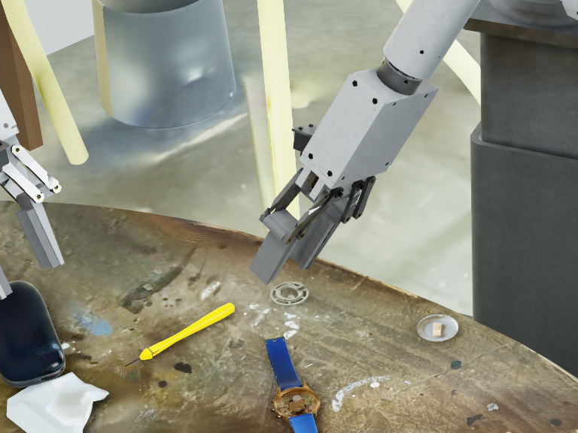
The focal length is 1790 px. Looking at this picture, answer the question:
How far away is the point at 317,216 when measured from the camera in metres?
1.527

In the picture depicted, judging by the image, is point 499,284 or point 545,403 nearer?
point 545,403

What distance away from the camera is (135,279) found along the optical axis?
5.438 ft

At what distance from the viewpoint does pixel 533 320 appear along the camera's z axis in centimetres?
192.1

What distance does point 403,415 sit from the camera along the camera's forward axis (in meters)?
1.472

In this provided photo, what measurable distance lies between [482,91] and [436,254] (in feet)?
5.204

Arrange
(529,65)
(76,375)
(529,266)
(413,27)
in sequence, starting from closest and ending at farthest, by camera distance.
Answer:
(413,27) < (76,375) < (529,65) < (529,266)

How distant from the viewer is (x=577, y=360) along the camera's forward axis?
192.4 centimetres

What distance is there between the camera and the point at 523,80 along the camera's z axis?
69.62 inches

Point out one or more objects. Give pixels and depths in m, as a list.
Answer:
- pale slotted ring [278,293]: 1.620 m
- watch [281,367]: 1.532 m
- yellow screwdriver [205,322]: 1.584 m
- white tissue [38,405]: 1.513 m
- glossy black case [25,359]: 1.526 m
- shallow round disc [448,329]: 1.557 m

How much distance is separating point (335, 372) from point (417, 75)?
0.264 meters

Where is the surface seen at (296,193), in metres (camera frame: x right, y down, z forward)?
(0.007, -0.020, 1.540)

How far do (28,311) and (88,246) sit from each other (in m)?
0.144

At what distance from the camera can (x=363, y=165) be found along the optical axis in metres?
1.513

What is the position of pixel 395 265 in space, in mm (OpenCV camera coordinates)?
(199, 92, 3352)

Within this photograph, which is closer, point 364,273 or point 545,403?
point 545,403

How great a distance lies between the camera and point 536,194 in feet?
5.992

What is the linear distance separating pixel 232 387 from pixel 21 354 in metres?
0.183
